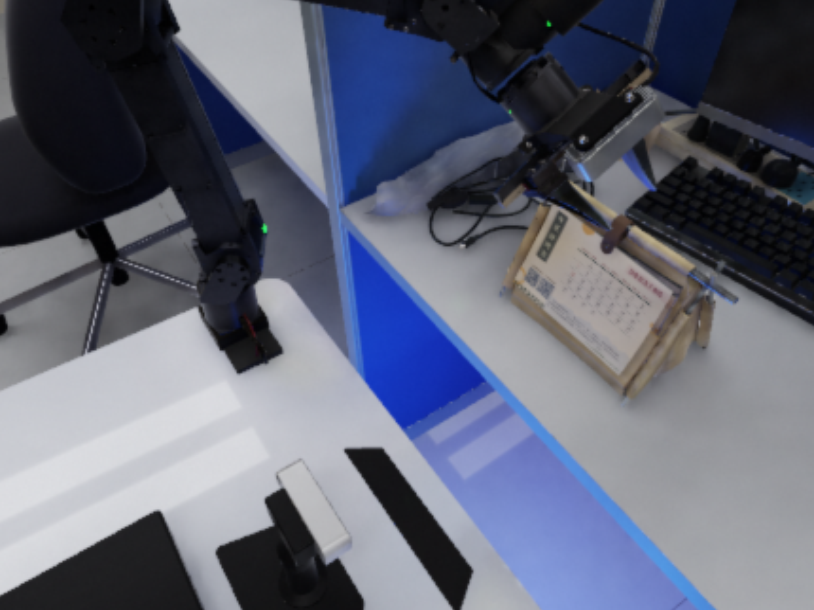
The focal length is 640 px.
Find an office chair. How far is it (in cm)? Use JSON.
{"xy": [82, 160], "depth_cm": 118.2}
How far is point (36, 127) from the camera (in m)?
1.12
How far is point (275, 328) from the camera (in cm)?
75.9
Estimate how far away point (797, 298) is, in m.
0.73
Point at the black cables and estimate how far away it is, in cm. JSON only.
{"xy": [455, 196], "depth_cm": 88.8}
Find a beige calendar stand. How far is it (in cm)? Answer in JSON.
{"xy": [638, 317], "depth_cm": 63.8}
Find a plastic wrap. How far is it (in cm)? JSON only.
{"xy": [498, 144], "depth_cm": 94.7}
